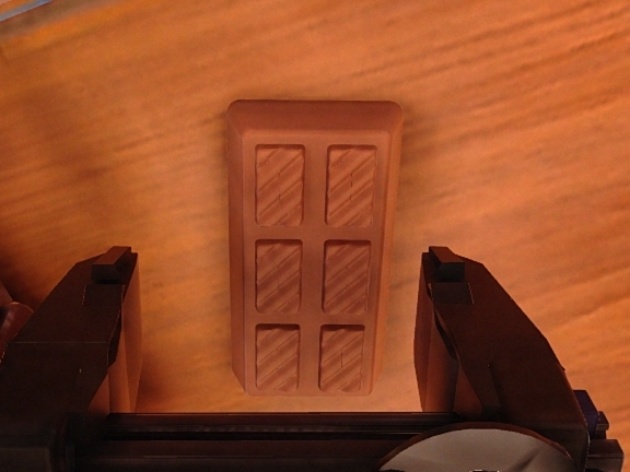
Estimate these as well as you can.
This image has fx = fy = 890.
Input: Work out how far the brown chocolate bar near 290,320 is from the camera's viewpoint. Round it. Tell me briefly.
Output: Approximately 19 cm.
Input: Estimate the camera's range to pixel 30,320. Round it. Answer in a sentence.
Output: That's 14 cm.
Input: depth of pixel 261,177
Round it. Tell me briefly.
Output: 17 cm or so.
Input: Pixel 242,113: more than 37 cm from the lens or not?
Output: No.
